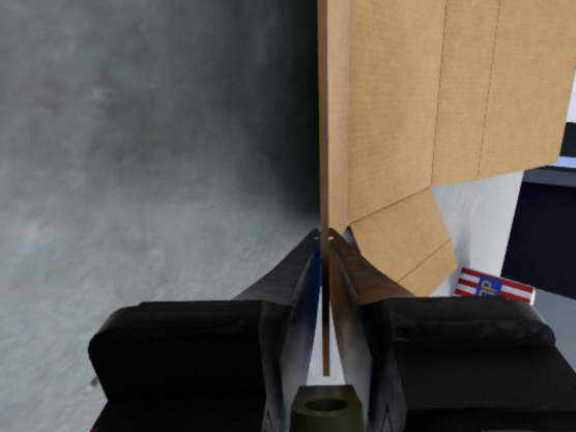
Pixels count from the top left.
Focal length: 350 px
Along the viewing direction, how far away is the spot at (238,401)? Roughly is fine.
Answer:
6 cm.
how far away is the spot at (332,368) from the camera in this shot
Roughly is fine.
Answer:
30 cm.
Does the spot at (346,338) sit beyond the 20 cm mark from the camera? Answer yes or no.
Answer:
No.
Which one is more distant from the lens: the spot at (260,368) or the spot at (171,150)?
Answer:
The spot at (171,150).
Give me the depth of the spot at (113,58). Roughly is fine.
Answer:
14 cm.
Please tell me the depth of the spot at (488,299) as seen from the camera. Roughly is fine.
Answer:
6 cm.
